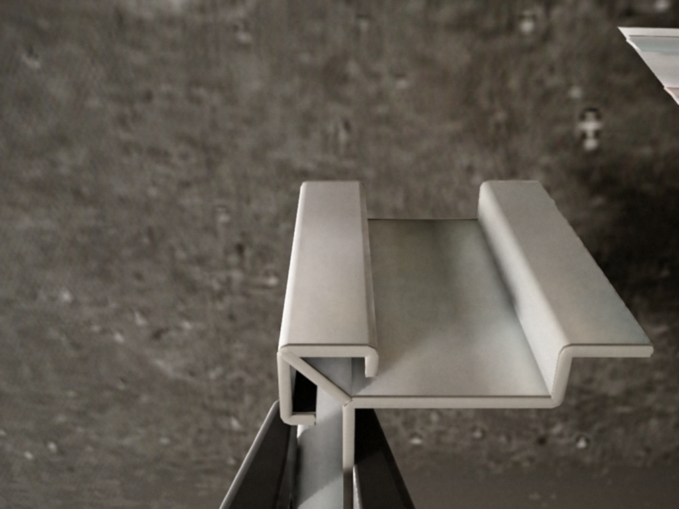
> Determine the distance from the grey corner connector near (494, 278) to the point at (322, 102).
10.6 cm or so.
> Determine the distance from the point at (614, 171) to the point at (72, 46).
17.0 cm or so.
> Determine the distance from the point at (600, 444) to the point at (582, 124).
12.7 cm or so.
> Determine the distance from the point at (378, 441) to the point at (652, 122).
14.4 cm or so.
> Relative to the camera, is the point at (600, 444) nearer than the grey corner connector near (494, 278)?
No.
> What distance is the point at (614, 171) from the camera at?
Estimated at 20.5 cm.
